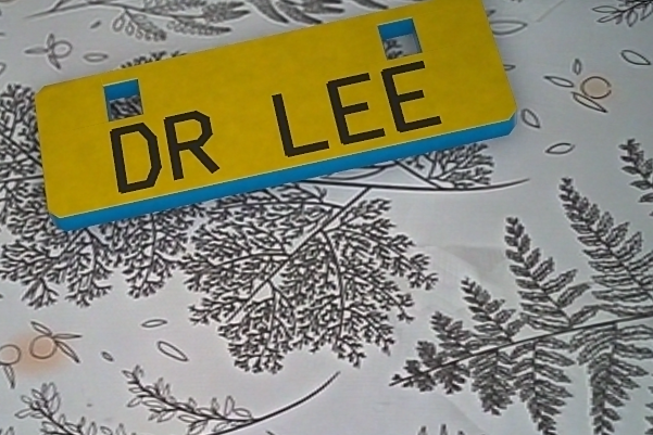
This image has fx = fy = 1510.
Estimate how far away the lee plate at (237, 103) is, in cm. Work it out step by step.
Actual size ≈ 12.4 cm
Opposite edges: (41, 161), (501, 60)
Apparent size = √((501 − 41)² + (161 − 60)²) = 471 px
Depth = focal length × actual size ÷ apparent size = 1510 × 12.4 ÷ 471 = 39.8 cm
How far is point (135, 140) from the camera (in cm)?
40.0
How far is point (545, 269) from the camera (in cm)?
37.1
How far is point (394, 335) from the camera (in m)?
0.368
